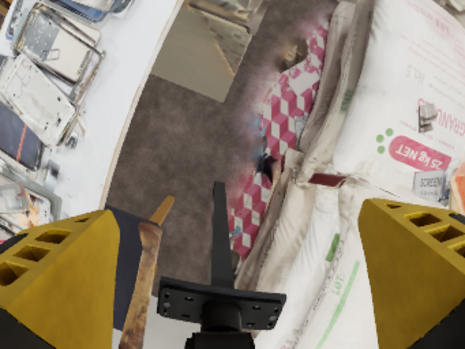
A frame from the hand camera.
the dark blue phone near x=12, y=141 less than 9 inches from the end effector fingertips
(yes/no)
No.
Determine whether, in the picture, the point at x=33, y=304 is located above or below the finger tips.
Below.
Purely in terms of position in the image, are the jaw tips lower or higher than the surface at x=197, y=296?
Higher.
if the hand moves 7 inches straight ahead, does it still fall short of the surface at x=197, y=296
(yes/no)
No.
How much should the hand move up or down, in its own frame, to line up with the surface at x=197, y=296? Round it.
12 inches down.
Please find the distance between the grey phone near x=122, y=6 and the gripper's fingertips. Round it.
13 inches.
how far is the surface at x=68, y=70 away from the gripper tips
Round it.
13 inches.
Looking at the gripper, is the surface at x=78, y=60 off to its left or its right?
Left.
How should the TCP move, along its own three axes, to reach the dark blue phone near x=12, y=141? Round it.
13 inches to the left, then 3 inches down, then 8 inches forward.
